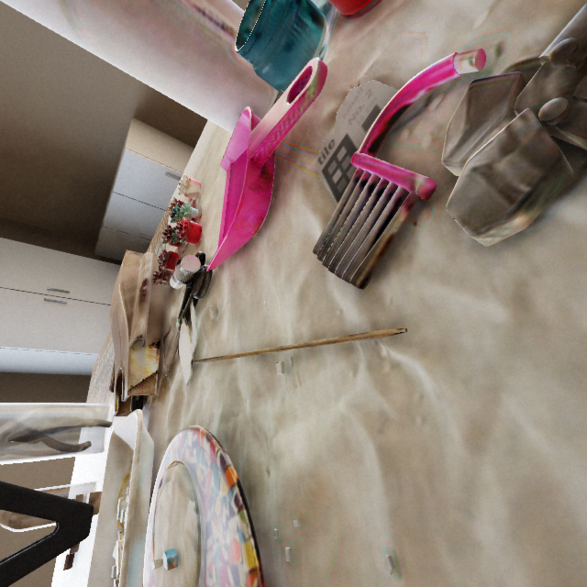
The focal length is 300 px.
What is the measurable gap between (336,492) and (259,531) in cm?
7.1

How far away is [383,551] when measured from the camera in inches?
4.53

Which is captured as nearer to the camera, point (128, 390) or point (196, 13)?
point (196, 13)

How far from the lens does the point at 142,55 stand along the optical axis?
24.1 centimetres

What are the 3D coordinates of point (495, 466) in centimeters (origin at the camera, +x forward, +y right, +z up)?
(9.4, 6.4, -5.5)

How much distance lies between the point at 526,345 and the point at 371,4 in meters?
0.245

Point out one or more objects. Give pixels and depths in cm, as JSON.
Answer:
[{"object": "small pink hand brush", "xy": [348, 232], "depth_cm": 15.8}, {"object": "tile nippers", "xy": [488, 189], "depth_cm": 9.8}, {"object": "pink plastic dustpan", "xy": [245, 180], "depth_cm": 22.7}]

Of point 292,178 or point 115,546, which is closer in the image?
point 292,178

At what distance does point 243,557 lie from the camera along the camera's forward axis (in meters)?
0.153

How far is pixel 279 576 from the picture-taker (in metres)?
0.156

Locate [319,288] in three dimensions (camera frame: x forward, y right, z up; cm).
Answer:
(18.2, 1.6, 0.3)

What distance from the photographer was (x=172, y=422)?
1.085 ft

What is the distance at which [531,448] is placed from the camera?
8.9 cm

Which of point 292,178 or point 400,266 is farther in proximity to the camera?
point 292,178

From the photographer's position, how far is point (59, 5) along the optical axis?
0.210m

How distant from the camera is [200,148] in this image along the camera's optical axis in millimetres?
497

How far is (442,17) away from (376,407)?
19.5 centimetres

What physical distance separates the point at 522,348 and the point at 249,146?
22.3 centimetres
